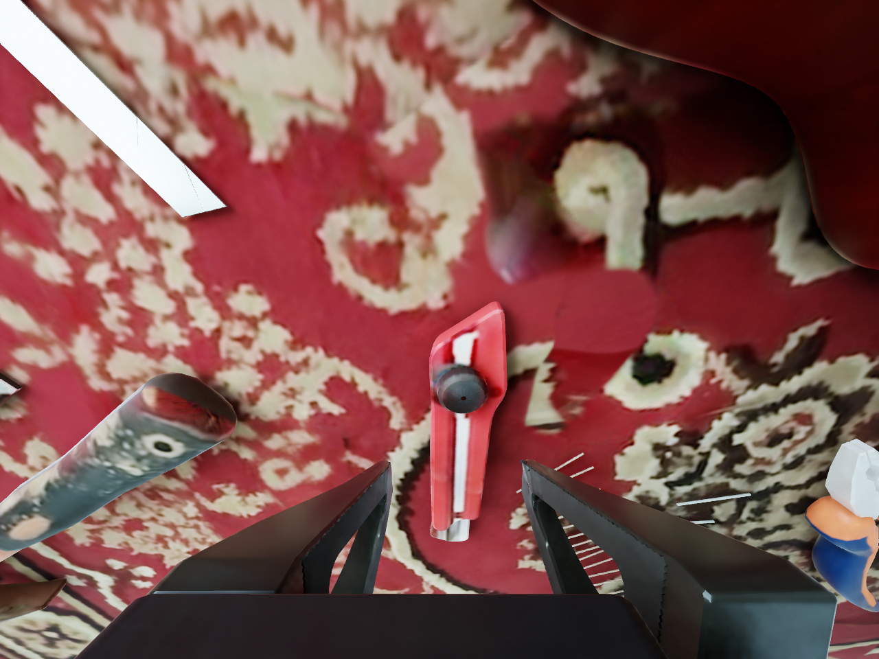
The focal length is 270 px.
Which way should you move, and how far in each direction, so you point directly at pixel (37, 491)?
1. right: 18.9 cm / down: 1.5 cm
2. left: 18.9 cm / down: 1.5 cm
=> 2
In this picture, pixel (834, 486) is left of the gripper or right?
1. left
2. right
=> 2
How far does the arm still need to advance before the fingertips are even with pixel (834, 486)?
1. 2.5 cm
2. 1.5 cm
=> 1
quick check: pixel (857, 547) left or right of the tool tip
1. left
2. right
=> 2
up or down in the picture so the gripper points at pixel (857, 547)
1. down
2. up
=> 1
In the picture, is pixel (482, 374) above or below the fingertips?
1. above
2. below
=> 1
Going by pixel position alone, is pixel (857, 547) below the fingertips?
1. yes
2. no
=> 1
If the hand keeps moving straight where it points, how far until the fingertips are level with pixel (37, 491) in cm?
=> 0.9 cm.
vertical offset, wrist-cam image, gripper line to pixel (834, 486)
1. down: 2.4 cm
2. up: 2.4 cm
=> 1
